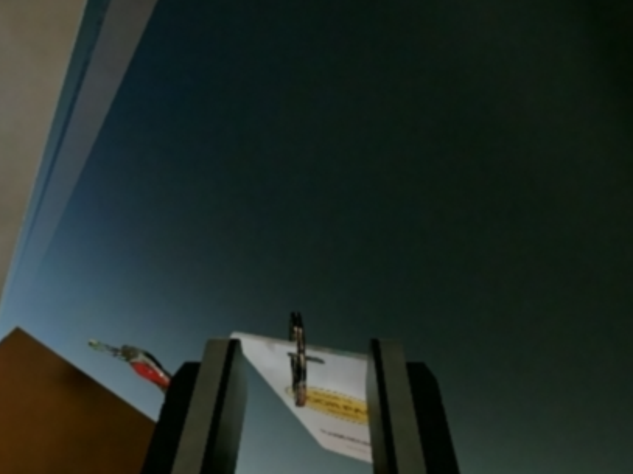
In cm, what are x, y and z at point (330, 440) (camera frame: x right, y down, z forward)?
(0.6, 8.4, 18.6)

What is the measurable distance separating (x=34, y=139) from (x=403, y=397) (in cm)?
53.9

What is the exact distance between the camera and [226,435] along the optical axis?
0.093 m

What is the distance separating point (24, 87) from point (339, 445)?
522 millimetres

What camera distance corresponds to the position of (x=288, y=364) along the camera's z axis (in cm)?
14.5

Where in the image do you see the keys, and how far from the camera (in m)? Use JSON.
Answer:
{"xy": [154, 369], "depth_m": 0.207}

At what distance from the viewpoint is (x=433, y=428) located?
0.090 meters

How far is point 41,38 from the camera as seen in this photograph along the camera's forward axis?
562 mm

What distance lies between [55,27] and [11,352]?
43.3 cm

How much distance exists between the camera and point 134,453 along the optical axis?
0.972 ft

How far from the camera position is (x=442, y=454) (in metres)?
0.086

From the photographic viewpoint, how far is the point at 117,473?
0.286 metres

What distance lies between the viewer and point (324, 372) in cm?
13.8

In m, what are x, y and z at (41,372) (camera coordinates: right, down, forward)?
(-0.166, 0.084, 0.285)
